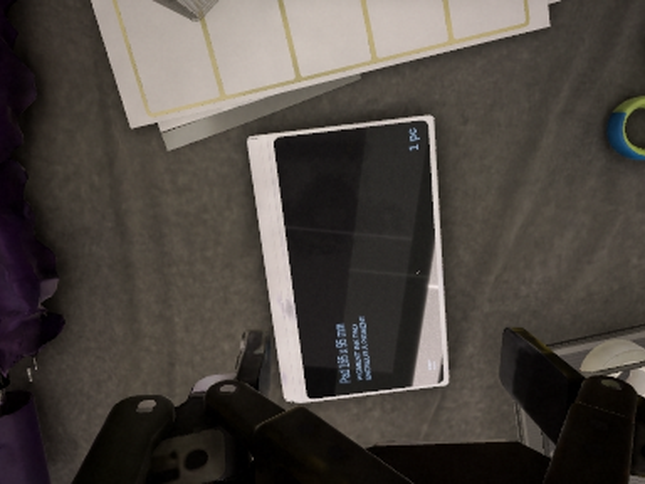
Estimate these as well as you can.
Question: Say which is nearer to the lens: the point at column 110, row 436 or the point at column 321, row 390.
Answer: point at column 110, row 436

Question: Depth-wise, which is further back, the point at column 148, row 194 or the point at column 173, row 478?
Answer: point at column 148, row 194

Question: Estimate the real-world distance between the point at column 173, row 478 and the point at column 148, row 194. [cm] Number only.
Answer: 23.0

